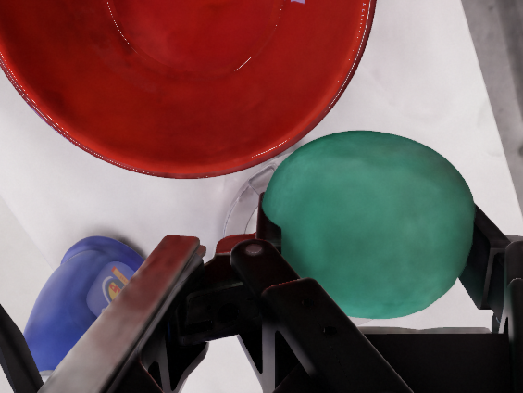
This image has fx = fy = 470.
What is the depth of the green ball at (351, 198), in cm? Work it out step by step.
Actual span ≈ 6.1 cm
Edge pixels: (293, 150), (455, 284)
Span in pixels = √((455 - 293)² + (284 - 150)²) = 210 px
Depth = focal length · actual span / span in pixels = 470 · 6.1 / 210 = 13.7 cm
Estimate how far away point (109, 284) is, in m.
0.272
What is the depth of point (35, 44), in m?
0.207
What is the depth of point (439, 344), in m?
0.092
